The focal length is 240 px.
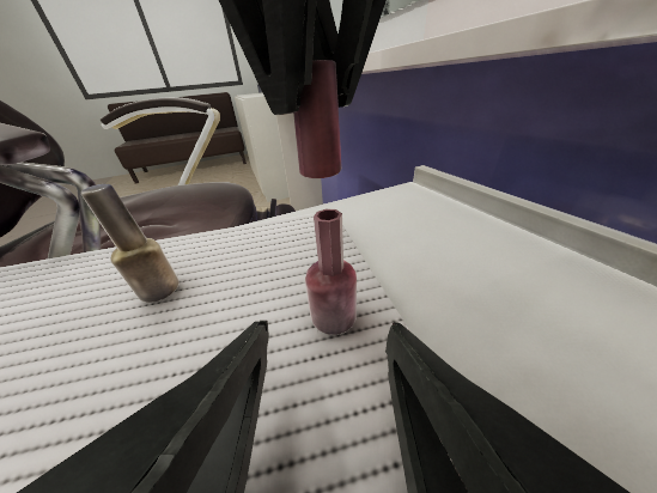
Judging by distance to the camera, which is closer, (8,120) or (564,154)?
(564,154)

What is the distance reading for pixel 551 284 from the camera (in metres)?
0.16

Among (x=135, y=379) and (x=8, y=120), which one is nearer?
(x=135, y=379)

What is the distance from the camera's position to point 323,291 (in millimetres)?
111

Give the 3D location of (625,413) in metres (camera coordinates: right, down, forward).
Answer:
(0.120, 0.068, 0.101)

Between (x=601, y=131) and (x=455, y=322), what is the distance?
495 mm

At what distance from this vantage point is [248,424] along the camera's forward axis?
0.07m

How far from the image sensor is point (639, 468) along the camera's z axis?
88mm

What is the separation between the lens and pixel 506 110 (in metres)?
0.51

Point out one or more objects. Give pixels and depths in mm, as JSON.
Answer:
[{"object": "nail polish bottle", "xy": [135, 271], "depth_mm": 140}]

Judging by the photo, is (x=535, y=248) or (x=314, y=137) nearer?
(x=314, y=137)

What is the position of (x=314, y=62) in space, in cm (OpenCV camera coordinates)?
(-0.4, -5.2, 6.6)

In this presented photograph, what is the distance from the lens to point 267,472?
86 millimetres

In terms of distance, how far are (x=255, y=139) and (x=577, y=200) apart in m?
1.84

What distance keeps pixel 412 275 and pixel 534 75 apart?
0.54 metres

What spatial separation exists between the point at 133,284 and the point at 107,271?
0.07m

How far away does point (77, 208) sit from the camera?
0.21 m

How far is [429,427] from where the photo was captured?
0.250 feet
